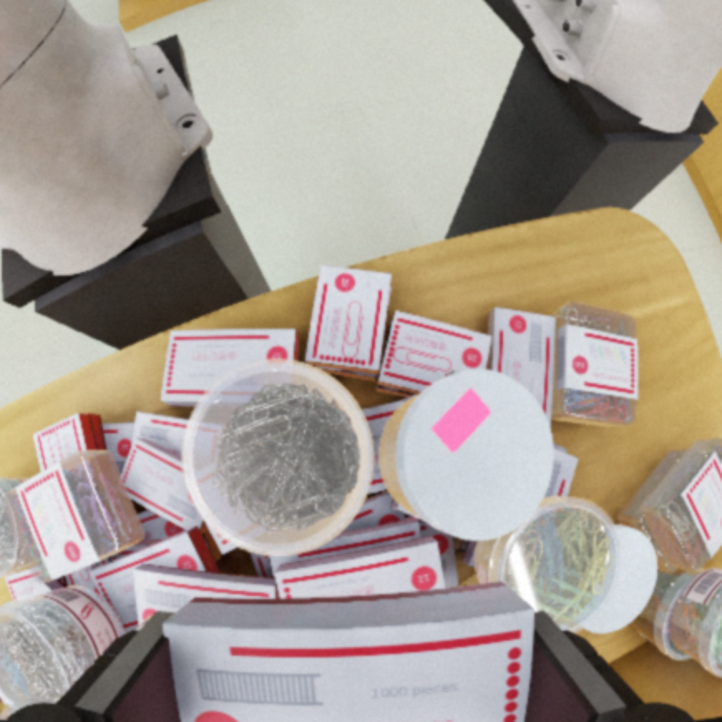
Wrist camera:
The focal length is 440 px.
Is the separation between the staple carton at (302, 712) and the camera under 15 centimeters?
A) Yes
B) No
A) Yes
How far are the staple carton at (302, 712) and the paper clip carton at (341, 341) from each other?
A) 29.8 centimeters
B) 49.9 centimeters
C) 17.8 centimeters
C) 17.8 centimeters
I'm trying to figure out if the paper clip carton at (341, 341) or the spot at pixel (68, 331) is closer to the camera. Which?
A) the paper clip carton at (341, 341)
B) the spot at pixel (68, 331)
A) the paper clip carton at (341, 341)
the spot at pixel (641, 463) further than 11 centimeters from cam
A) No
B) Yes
B) Yes
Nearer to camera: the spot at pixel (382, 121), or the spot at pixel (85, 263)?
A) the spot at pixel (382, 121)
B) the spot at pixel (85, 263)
B) the spot at pixel (85, 263)
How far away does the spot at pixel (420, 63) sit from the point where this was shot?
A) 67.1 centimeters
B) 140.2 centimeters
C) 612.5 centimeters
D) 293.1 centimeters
B) 140.2 centimeters
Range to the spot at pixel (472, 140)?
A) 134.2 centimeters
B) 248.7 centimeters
A) 134.2 centimeters
